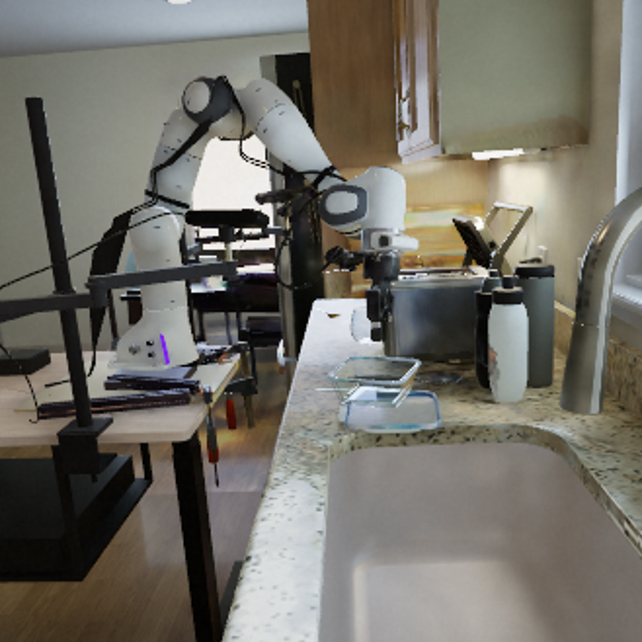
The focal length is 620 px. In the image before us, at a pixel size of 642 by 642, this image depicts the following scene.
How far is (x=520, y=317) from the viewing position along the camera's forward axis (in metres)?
1.138

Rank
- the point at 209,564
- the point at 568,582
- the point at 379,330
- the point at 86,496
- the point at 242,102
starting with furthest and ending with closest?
the point at 86,496 → the point at 209,564 → the point at 242,102 → the point at 379,330 → the point at 568,582

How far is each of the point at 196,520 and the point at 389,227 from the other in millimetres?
836

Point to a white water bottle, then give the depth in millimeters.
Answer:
(512, 365), 1154 millimeters

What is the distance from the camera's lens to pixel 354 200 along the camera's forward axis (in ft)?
4.137

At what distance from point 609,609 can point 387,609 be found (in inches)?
12.89

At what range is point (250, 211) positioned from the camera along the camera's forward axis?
107.2 centimetres

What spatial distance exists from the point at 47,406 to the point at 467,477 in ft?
2.985

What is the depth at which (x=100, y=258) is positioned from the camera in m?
1.477

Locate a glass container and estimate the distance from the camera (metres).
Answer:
[397, 371], 1.264 metres

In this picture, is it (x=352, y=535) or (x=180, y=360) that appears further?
(x=180, y=360)

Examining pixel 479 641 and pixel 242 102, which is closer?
pixel 479 641

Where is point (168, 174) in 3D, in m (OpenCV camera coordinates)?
(-0.355, -0.342, 1.457)

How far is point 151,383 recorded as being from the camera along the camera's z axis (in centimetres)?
152.3

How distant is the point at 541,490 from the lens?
3.540 ft

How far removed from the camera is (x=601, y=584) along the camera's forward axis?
2.844 feet

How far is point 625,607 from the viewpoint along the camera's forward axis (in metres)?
0.795

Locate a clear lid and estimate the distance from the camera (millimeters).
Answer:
(367, 418), 1145 millimeters

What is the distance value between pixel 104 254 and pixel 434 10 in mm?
902

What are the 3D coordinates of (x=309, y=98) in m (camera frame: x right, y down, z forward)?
(-0.042, -0.785, 2.206)
